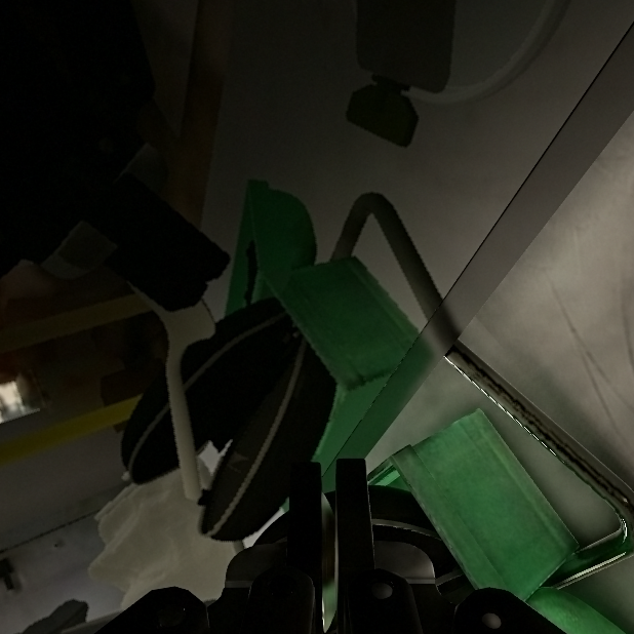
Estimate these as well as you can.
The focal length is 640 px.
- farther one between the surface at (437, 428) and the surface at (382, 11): The surface at (437, 428)
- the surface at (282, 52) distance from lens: 8.7 centimeters
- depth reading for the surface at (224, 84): 8.6 centimeters
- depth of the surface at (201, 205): 10.3 centimeters
